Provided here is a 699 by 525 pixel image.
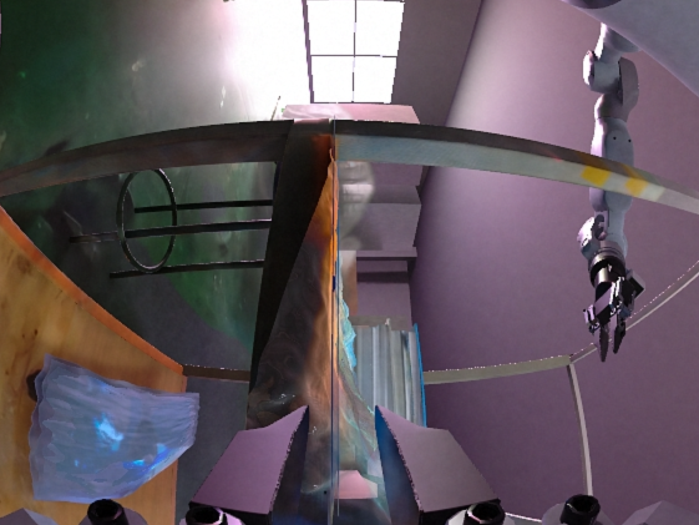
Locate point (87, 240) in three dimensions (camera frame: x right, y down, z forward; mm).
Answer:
(-705, -60, 643)

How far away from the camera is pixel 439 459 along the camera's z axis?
0.157ft

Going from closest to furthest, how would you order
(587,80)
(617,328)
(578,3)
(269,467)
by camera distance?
(269,467)
(578,3)
(617,328)
(587,80)

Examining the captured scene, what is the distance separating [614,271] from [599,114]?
31.1 centimetres

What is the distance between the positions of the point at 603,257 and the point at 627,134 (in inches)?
9.75

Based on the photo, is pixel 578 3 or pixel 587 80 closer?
pixel 578 3

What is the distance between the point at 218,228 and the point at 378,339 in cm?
43.3

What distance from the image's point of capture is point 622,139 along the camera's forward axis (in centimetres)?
39.2

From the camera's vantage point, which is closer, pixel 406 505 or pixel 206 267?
pixel 406 505

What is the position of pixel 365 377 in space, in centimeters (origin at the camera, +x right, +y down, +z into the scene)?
(2.6, 18.1, 47.6)

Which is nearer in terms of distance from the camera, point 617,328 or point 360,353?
point 617,328

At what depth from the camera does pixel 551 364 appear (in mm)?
1109

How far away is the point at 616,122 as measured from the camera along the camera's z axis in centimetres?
40.0

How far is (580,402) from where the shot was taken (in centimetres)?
101.5

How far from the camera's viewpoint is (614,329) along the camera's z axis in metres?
0.290

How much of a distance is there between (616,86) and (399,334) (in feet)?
2.143

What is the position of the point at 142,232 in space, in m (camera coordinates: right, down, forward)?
(-0.510, -0.074, 0.659)

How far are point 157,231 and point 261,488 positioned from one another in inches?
30.59

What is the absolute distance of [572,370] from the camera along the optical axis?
1097mm

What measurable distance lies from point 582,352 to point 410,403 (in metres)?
1.069

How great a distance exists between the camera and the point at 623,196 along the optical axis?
40.9cm

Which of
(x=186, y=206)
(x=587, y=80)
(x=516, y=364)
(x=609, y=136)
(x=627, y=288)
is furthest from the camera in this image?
(x=516, y=364)

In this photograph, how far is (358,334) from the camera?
20.32 inches
